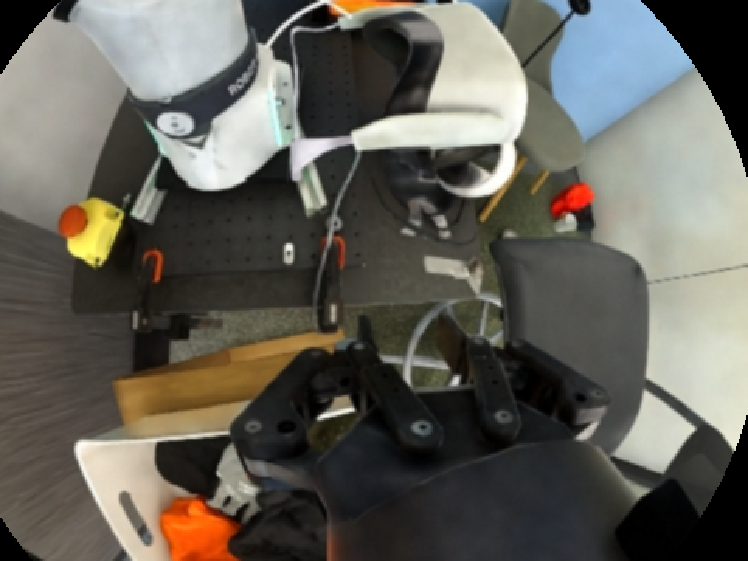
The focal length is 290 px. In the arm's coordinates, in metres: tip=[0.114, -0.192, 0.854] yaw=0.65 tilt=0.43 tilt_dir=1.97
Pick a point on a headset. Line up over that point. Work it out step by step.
Headset: pixel (464, 65)
Going straight down, the gripper lands at: (331, 322)
Gap right in the picture: about 0.045 m
Gap up in the picture: about 0.176 m
Picture right, in the arm's axes = (cos(yaw), sin(yaw)) = (cos(0.65), sin(0.65)) = (0.796, 0.605)
Picture up, in the arm's axes = (-sin(yaw), cos(yaw)) = (-0.605, 0.796)
Move = gap right * picture right + gap up * picture up = 0.045 * (0.796, 0.605) + 0.176 * (-0.605, 0.796) = (-0.071, 0.167) m
Goal = tip + move = (0.114, -0.192) + (-0.071, 0.167) = (0.043, -0.025) m
Distance to move = sqrt((-0.071)^2 + 0.167^2) = 0.181 m
Lined up before moving (within 0.02 m)? 0.181 >= 0.02, so no
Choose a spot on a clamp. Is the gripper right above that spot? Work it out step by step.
Clamp: pixel (332, 285)
Going straight down, the gripper lands at: (331, 322)
Gap right in the picture: about -0.036 m
Gap up in the picture: about 0.040 m
Picture right, in the arm's axes = (cos(yaw), sin(yaw)) = (cos(0.65), sin(0.65)) = (0.796, 0.605)
Picture up, in the arm's axes = (-sin(yaw), cos(yaw)) = (-0.605, 0.796)
Move = gap right * picture right + gap up * picture up = -0.036 * (0.796, 0.605) + 0.040 * (-0.605, 0.796) = (-0.053, 0.010) m
Goal = tip + move = (0.114, -0.192) + (-0.053, 0.010) = (0.061, -0.182) m
Distance to move = sqrt((-0.053)^2 + 0.010^2) = 0.054 m
Lined up (within 0.02 m)? 0.054 >= 0.02, so no
